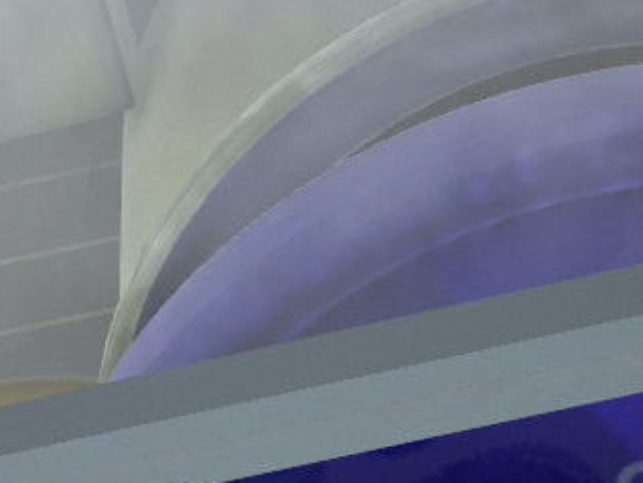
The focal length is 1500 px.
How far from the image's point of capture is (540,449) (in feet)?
0.327

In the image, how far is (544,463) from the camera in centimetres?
10.0

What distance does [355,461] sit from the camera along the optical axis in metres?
0.099

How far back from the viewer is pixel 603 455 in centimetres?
10.0

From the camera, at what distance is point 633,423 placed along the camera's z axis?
3.91 inches
